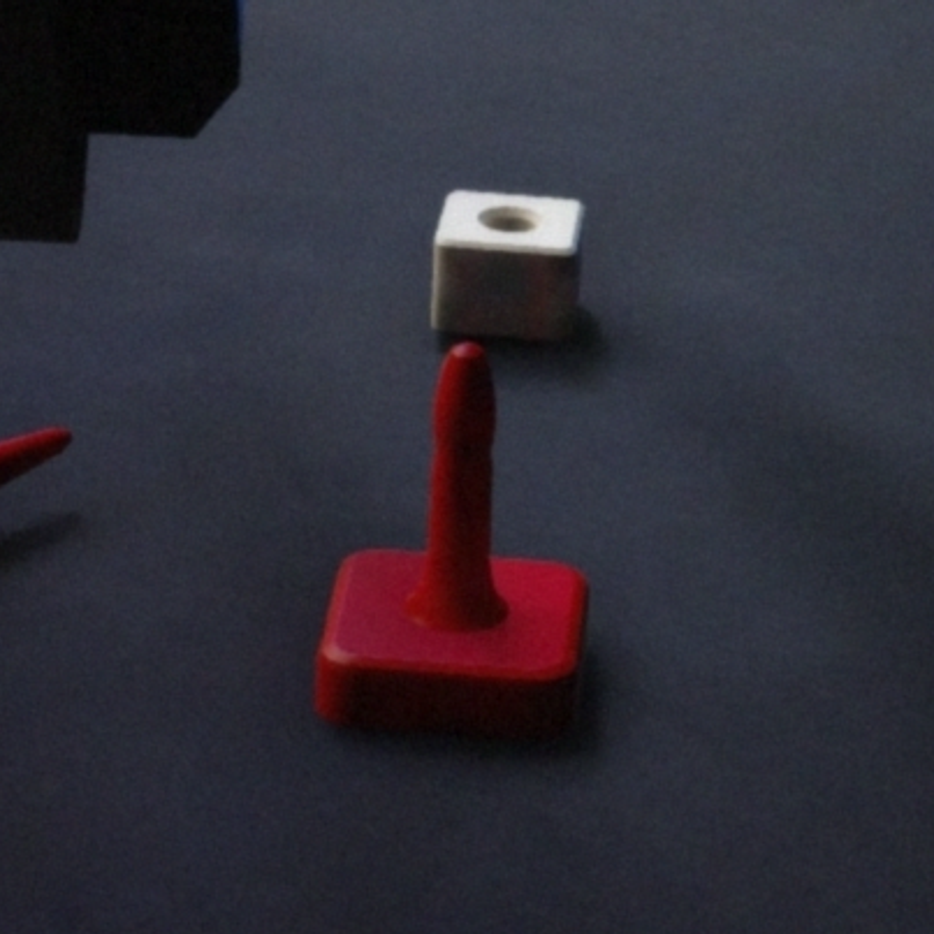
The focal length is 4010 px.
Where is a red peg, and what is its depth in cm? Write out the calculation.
Location: (501, 675)
Opposite edges: (444, 736), (477, 345)
Size in pixels = sqrt((477 - 444)^2 + (736 - 345)^2) = 392 px
True size ≈ 3.8 cm
Distance = focal length * true size / size in pixels = 4010 * 3.8 / 392 = 38.9 cm
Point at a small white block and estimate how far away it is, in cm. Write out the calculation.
Location: (534, 281)
Opposite edges: (433, 260), (581, 272)
Size in pixels = sqrt((581 - 433)^2 + (272 - 260)^2) = 148 px
True size ≈ 1.8 cm
Distance = focal length * true size / size in pixels = 4010 * 1.8 / 148 = 48.8 cm
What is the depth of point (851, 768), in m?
0.392
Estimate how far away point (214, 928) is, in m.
0.359
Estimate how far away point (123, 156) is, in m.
0.521
